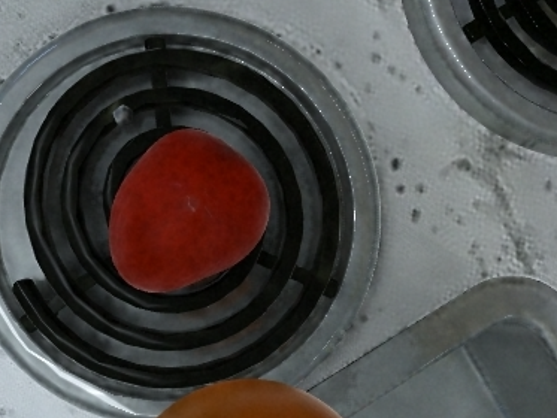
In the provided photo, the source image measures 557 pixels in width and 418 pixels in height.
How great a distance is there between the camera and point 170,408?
0.333 ft

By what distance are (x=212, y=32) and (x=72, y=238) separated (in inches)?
3.02

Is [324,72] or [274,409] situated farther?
[324,72]

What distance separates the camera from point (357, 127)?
0.713 feet

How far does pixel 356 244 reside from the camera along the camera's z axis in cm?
21.5

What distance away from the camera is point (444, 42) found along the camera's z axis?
0.22m

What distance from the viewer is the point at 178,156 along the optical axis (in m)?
0.17

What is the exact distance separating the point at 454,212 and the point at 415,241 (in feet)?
0.06

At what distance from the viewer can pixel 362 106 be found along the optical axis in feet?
0.75

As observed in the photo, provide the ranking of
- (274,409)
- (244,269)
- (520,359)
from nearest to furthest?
(274,409)
(244,269)
(520,359)

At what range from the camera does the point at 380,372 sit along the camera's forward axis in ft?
0.74

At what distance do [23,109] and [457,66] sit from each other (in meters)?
0.14

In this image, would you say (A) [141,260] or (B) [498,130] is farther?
(B) [498,130]

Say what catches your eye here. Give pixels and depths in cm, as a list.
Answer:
- red fruit [185,181]: 16.5 cm

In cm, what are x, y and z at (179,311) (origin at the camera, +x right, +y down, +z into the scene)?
(-3.0, 3.1, 20.2)

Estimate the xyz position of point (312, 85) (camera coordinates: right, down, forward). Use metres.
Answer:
(0.011, -0.039, 0.214)

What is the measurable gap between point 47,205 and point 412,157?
4.77 inches

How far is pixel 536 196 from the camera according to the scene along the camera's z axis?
23.5 centimetres
